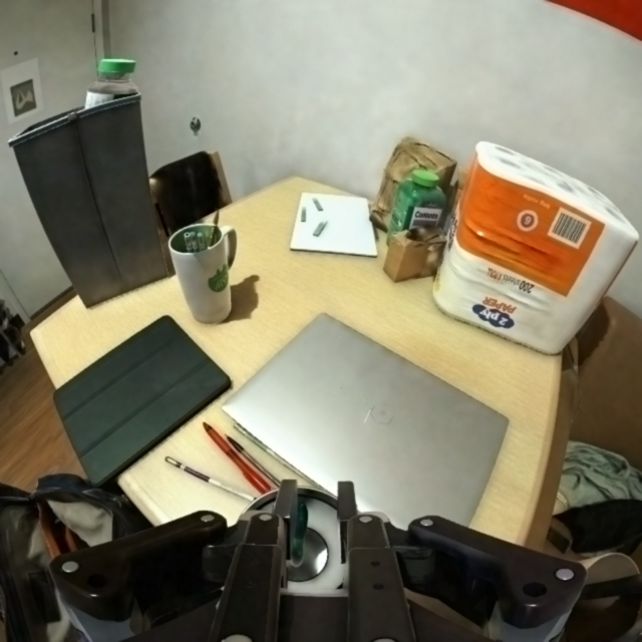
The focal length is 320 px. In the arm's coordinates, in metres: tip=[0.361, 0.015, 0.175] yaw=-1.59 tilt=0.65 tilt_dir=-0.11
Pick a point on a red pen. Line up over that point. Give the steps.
Red pen: pixel (257, 485)
Where the gripper would land: (305, 536)
Offset right in the picture ≈ -0.058 m
Offset up in the picture ≈ 0.060 m
Picture right, in the arm's axes = (cos(yaw), sin(yaw)) = (cos(-1.59), sin(-1.59)) = (-0.019, -1.000)
Picture up, in the arm's axes = (-sin(yaw), cos(yaw)) = (1.000, -0.019)
Move = offset right × picture right + offset up × picture up = -0.058 × (-0.019, -1.000) + 0.060 × (1.000, -0.019) = (0.061, 0.057) m
Goal = tip + move = (0.361, 0.015) + (0.061, 0.057) = (0.422, 0.072) m
Distance to move = √(0.061² + 0.057²) = 0.083 m
Lined up to begin with (within 0.02 m)? 0.083 ≥ 0.02, so no
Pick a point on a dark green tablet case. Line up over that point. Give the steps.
Dark green tablet case: pixel (159, 396)
Where the gripper would land: (305, 536)
Offset right in the picture ≈ -0.209 m
Offset up in the picture ≈ 0.166 m
Picture right, in the arm's axes = (cos(yaw), sin(yaw)) = (cos(-1.59), sin(-1.59)) = (-0.019, -1.000)
Picture up, in the arm's axes = (-sin(yaw), cos(yaw)) = (1.000, -0.019)
Move = offset right × picture right + offset up × picture up = -0.209 × (-0.019, -1.000) + 0.166 × (1.000, -0.019) = (0.170, 0.206) m
Goal = tip + move = (0.361, 0.015) + (0.170, 0.206) = (0.531, 0.221) m
Distance to move = √(0.170² + 0.206²) = 0.267 m
Lined up to begin with (within 0.02 m)? 0.267 ≥ 0.02, so no
